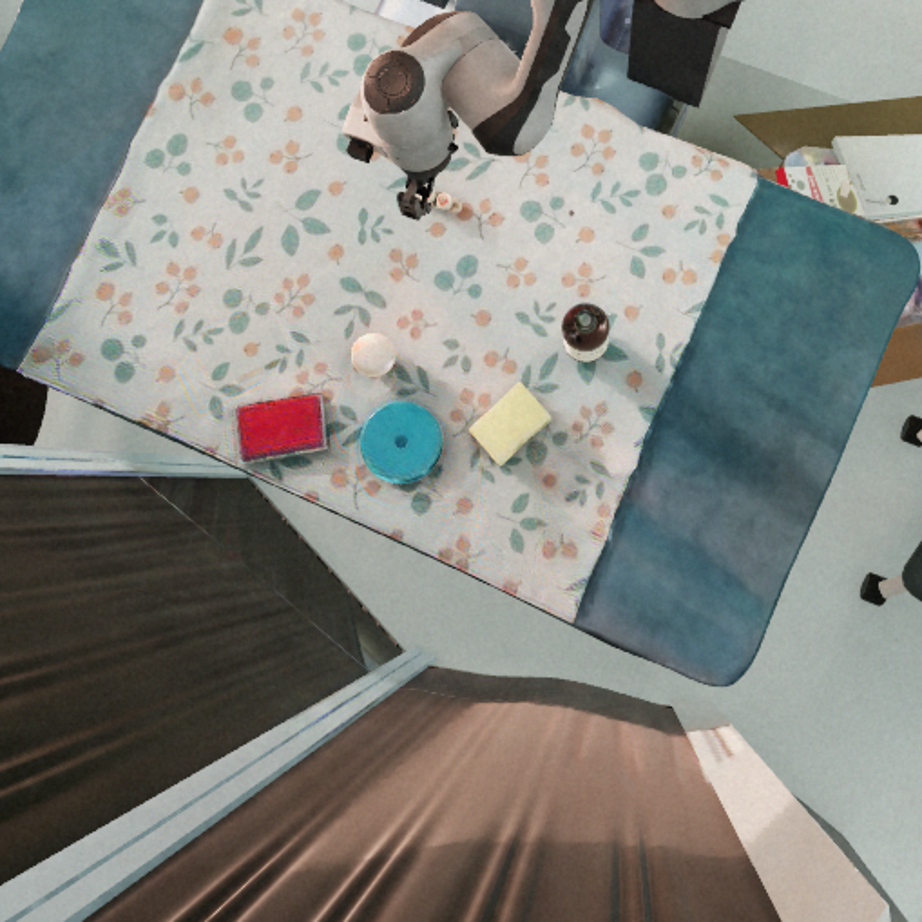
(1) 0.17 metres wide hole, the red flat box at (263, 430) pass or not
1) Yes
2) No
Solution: 1
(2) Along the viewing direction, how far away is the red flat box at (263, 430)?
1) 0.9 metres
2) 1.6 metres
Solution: 2
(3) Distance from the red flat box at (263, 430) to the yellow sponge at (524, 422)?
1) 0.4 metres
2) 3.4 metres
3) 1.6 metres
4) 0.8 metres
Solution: 1
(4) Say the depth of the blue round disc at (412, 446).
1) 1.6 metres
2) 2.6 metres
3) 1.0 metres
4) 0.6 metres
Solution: 1
